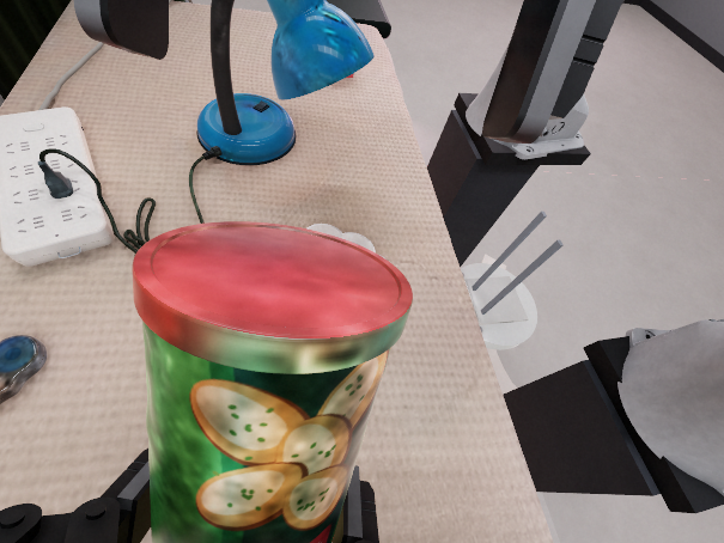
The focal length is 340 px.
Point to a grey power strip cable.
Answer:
(44, 104)

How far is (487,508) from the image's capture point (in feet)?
1.017

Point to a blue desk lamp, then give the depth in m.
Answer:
(320, 61), 0.319 m

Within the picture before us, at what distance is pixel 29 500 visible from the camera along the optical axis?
25.6 centimetres

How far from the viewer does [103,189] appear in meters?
0.420

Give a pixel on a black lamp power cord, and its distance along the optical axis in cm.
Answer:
(77, 162), 34.6 cm

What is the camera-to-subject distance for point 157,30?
8.1 cm

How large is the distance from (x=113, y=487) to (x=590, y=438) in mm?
484

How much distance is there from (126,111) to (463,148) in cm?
55.6

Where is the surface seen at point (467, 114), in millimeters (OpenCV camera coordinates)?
(190, -285, 618)

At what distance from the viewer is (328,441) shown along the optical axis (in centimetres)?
8.0

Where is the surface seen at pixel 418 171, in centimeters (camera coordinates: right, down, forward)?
(9.0, -16.0, 54.4)

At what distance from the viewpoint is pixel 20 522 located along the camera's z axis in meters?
0.091

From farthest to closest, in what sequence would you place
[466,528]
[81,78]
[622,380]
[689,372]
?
[81,78] → [622,380] → [689,372] → [466,528]

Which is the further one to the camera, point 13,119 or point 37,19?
point 37,19

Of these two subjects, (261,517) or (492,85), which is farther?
(492,85)

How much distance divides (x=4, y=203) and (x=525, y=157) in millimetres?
707

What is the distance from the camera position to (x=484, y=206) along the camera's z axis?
2.348 ft

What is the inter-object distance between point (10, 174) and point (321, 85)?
0.367 m

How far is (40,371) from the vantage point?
30.3 cm
